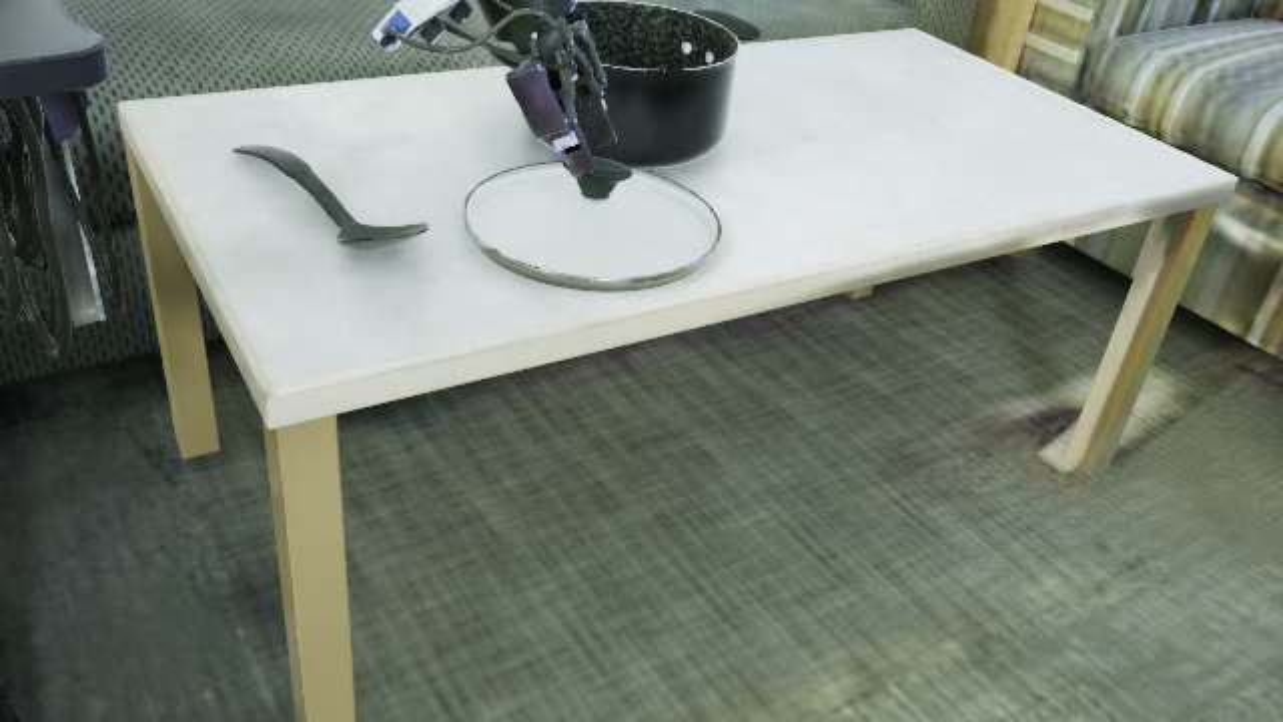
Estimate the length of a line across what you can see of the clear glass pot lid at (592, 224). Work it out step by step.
Actual span ≈ 23.1 cm
Edge pixels: (463, 206), (719, 242)
Apparent span = √((719 - 463)² + (242 - 206)²) = 259 px
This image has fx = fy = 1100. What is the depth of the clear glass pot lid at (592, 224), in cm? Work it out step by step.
Distance from the camera = focal length × actual span / apparent span = 1100 × 23.1 / 259 = 98.1 cm
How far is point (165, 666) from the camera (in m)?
1.09
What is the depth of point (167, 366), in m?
1.27
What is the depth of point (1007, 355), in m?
1.75
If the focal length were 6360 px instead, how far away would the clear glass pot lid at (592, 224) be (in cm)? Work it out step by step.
Distance from the camera = focal length × actual span / apparent span = 6360 × 23.1 / 259 = 567.2 cm
